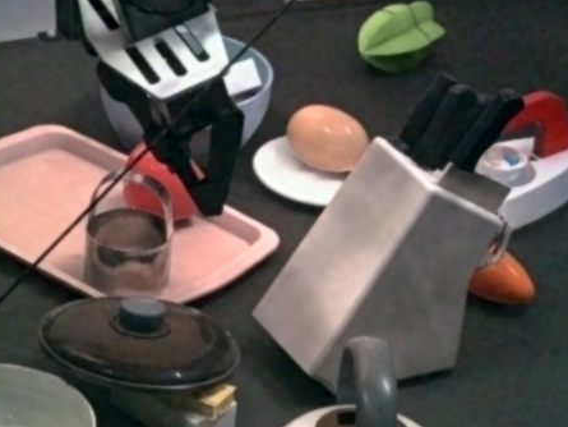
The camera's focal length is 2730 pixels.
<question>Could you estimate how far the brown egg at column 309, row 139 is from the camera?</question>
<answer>6.1 ft.</answer>
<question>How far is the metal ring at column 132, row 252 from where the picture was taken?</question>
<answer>5.5 ft from the camera.</answer>
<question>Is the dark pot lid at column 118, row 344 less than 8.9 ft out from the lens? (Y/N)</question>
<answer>Y</answer>
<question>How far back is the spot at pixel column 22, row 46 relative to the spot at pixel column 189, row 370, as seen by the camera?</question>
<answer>1.5 ft.</answer>
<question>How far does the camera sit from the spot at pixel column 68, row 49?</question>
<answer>About 6.6 ft.</answer>
